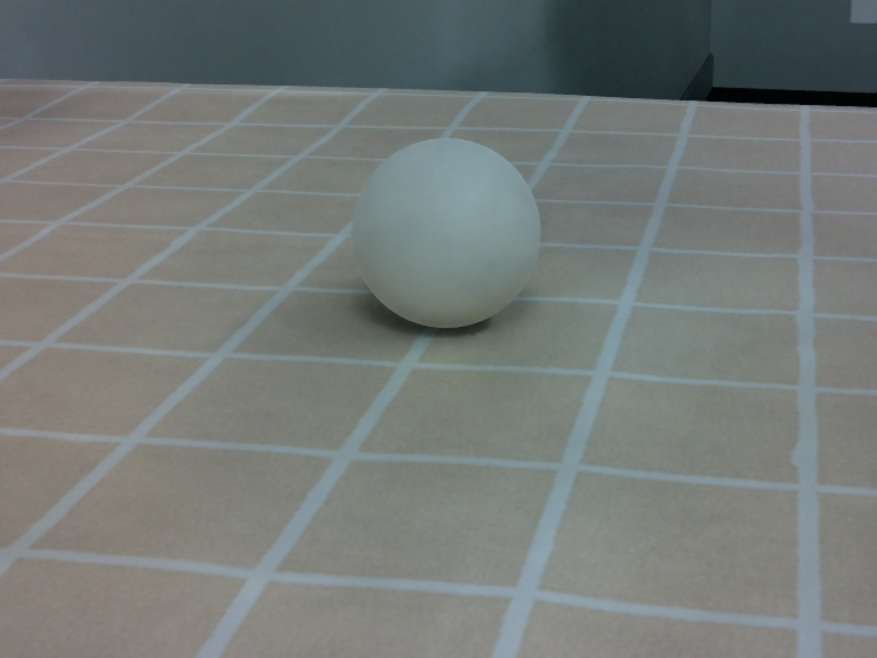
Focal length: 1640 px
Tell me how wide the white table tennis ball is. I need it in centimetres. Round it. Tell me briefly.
Probably around 4 centimeters.
